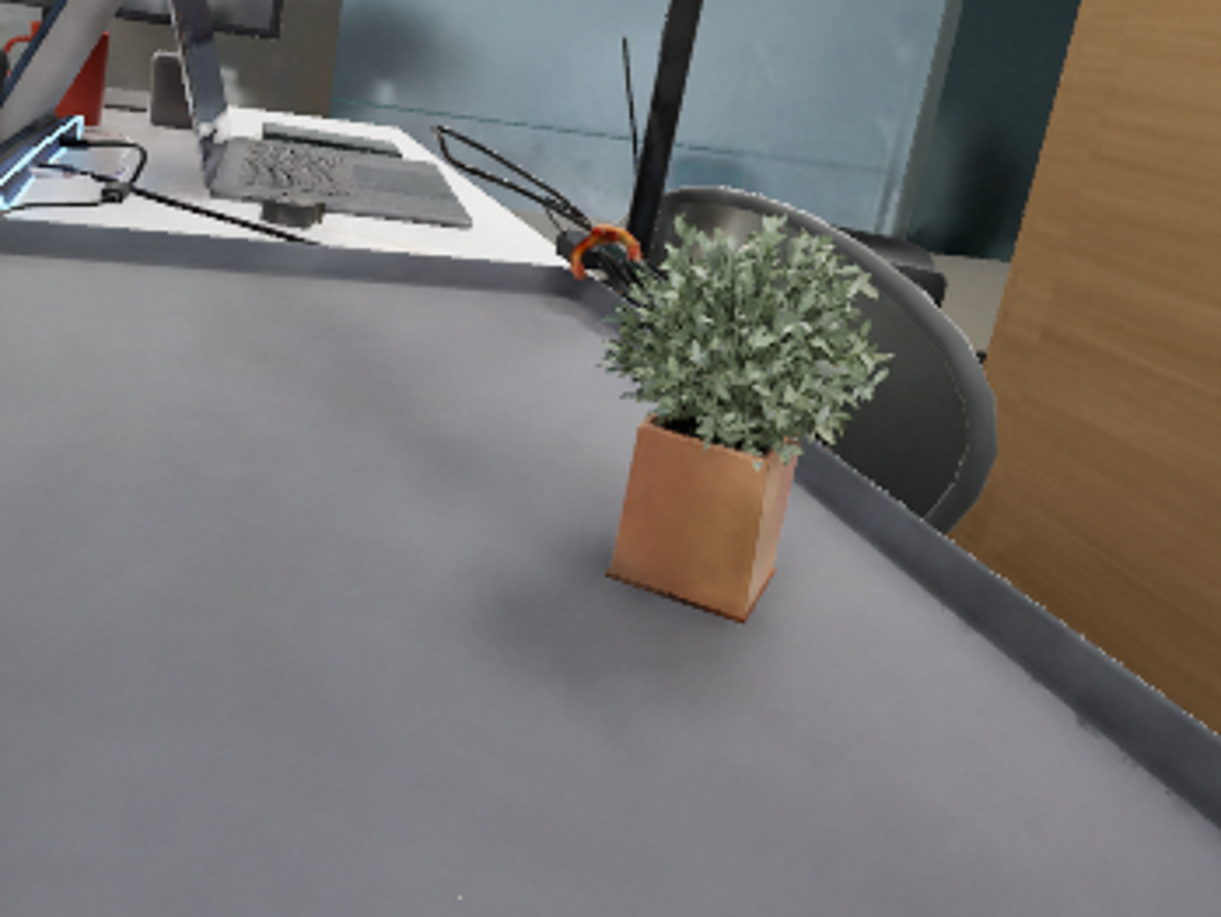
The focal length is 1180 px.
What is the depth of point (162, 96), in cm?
145.0
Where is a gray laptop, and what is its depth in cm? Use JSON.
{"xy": [236, 166], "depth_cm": 123.6}
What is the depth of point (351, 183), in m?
1.252
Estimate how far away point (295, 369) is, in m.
0.676
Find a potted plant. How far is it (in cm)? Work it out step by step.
Position in the image: (694, 533)
Opposite edges: (614, 580), (807, 234)
Apparent size = √((807 - 614)² + (580 - 234)²) = 396 px
Physical size ≈ 16.3 cm
Distance = focal length × physical size / apparent size = 1180 × 16.3 / 396 = 48.6 cm
